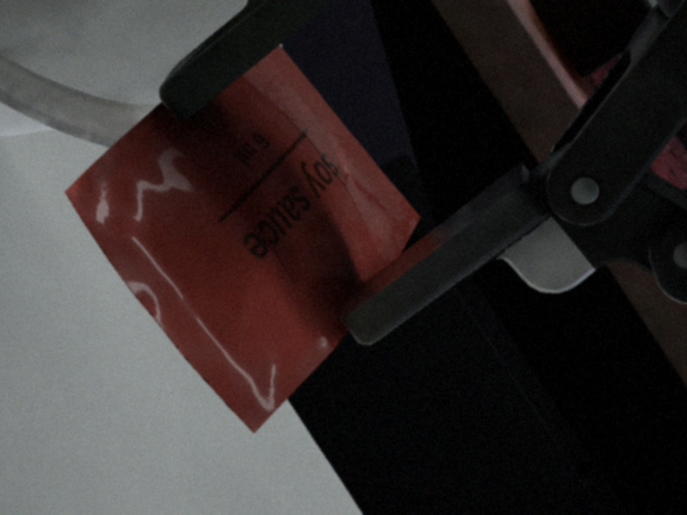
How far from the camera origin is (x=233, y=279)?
50.0cm

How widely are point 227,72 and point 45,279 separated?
0.473 feet

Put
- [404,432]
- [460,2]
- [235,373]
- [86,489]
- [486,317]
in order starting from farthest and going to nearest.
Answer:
1. [486,317]
2. [404,432]
3. [460,2]
4. [86,489]
5. [235,373]

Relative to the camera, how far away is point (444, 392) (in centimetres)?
208.1

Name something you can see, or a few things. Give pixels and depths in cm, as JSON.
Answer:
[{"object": "red flat packet", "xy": [235, 254], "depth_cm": 50.2}]

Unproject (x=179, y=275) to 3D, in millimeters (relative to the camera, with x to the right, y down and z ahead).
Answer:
(-26, 3, 495)

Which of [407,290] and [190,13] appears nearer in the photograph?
[407,290]

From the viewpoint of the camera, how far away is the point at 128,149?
0.50 metres

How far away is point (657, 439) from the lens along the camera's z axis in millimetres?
1214

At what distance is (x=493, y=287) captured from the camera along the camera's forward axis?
1.23m

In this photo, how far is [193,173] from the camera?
1.658 ft

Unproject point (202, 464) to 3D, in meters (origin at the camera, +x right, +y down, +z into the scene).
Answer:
(-0.029, 0.042, 0.641)

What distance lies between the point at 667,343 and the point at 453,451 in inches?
34.10

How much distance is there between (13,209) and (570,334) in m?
0.60

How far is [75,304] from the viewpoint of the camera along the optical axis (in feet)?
2.09

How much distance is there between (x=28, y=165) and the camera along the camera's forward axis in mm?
651

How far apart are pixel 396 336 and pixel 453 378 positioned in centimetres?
5.6

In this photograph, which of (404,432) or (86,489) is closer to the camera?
(86,489)
